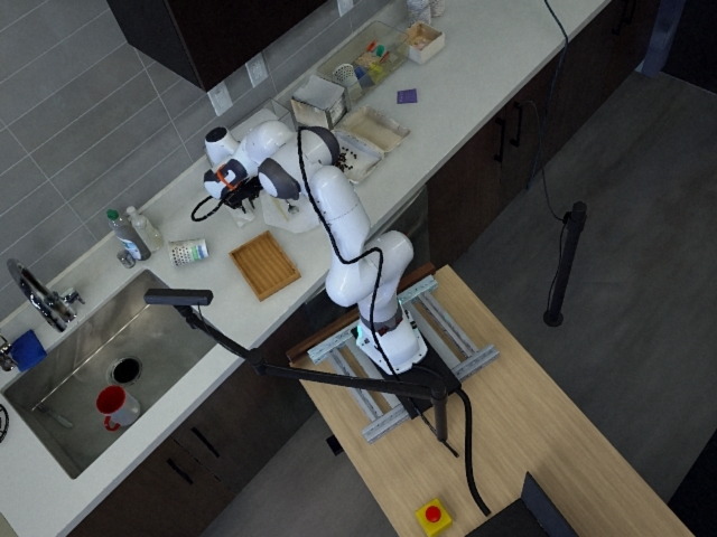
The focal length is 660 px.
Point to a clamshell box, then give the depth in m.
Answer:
(369, 137), 2.345 m

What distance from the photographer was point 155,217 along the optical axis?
2.226 m

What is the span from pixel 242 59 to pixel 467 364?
1.039 metres

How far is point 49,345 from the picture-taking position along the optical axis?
2.054m

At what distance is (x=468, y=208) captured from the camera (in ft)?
8.964

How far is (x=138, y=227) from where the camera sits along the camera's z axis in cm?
211.3

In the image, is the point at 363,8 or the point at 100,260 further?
the point at 363,8

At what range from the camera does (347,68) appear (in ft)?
8.029

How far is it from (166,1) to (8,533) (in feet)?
4.644

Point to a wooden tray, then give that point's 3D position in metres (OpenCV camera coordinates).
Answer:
(275, 270), at (-0.263, 0.005, 2.087)

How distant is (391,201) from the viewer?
218.4 centimetres

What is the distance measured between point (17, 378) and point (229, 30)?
124.0 cm

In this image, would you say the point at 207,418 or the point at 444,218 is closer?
the point at 207,418

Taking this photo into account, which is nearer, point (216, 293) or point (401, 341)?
point (401, 341)

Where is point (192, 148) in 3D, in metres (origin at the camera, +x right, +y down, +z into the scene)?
(-0.556, -0.402, 2.208)

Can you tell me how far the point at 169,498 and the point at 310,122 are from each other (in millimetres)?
1370

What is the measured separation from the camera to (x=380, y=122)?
93.56 inches

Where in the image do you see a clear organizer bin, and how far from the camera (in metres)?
[391,62], 2.461 metres

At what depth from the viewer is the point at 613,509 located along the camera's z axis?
1671 mm

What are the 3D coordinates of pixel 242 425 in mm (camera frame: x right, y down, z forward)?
(-392, 533, 2237)
